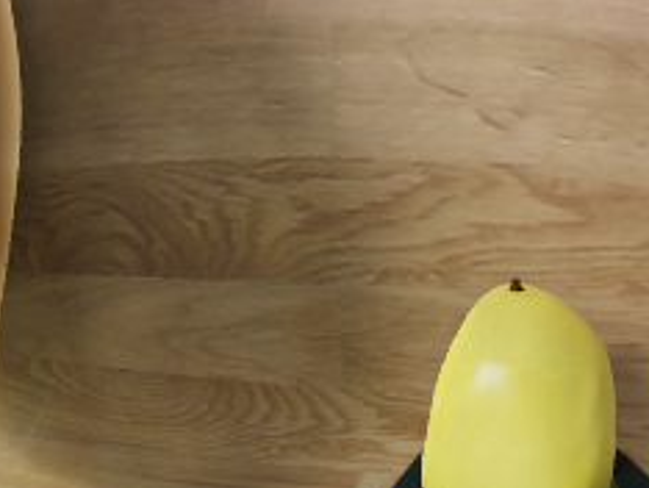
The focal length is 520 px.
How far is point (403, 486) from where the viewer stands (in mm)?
131

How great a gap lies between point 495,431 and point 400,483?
0.126 ft

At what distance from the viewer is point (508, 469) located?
106 mm

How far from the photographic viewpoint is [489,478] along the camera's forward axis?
4.29 inches

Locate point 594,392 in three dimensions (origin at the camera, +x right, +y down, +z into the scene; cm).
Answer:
(6.3, 3.5, 10.8)

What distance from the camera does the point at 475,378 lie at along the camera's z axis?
113 mm

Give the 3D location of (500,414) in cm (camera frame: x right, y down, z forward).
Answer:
(3.9, 3.8, 10.8)

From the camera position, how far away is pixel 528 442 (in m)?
0.10

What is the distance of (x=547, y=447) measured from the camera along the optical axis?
0.10 metres

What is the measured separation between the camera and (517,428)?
10.6 centimetres

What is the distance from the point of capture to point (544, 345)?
11.0 centimetres

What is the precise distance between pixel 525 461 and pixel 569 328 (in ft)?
0.11
